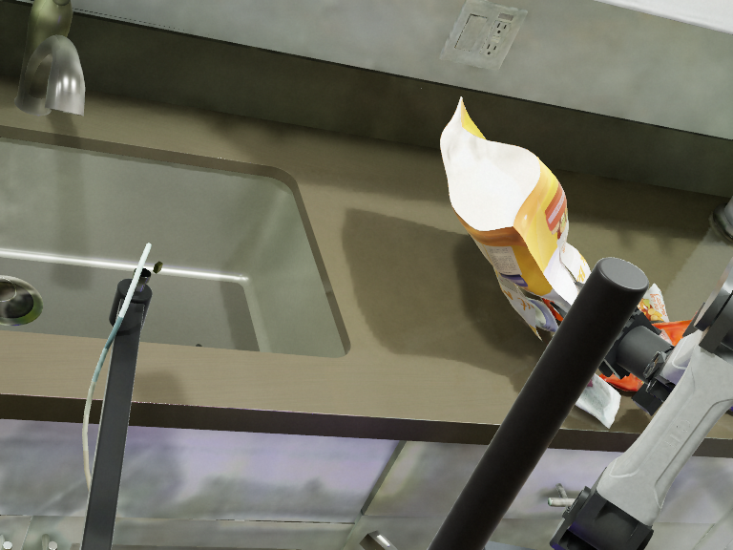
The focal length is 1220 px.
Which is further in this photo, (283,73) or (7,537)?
(283,73)

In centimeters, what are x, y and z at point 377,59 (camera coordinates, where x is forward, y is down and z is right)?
(187.6, -33.2, 1.7)

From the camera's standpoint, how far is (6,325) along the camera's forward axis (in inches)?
64.88

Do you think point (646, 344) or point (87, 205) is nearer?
point (646, 344)

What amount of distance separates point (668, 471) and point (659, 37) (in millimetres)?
999

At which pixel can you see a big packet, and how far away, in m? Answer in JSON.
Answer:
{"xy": [523, 222], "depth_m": 1.433}

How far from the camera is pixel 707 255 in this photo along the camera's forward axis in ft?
6.718

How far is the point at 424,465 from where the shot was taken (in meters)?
1.550

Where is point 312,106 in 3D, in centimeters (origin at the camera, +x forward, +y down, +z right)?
(187.5, -25.9, -8.3)

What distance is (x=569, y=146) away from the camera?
2.073 meters

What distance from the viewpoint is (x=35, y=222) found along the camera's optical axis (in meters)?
1.735

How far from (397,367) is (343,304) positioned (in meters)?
0.118

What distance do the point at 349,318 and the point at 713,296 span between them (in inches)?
21.61

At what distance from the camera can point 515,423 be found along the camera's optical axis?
2.322ft

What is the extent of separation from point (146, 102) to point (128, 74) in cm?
4.9

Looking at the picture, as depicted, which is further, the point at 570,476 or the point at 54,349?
the point at 570,476

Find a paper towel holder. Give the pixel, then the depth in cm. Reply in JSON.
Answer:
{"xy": [723, 229], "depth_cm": 212.1}

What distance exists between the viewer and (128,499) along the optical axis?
1.451 m

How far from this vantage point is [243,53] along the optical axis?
5.906ft
